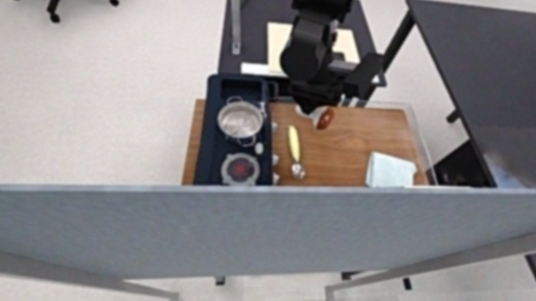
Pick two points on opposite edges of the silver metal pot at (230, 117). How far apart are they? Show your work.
Actual size ≈ 9.6 cm
Edges: (219, 112), (258, 130)
Size in pixels = √((258 − 219)² + (130 − 112)²) = 43 px
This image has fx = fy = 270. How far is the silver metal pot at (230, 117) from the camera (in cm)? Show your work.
Distance = focal length × actual size / size in pixels = 270 × 9.6 / 43 = 60.3 cm
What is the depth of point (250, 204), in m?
0.193
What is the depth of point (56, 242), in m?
0.262
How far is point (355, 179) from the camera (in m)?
0.661
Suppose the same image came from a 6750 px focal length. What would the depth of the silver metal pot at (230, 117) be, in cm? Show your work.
Distance = focal length × actual size / size in pixels = 6750 × 9.6 / 43 = 1507.0 cm
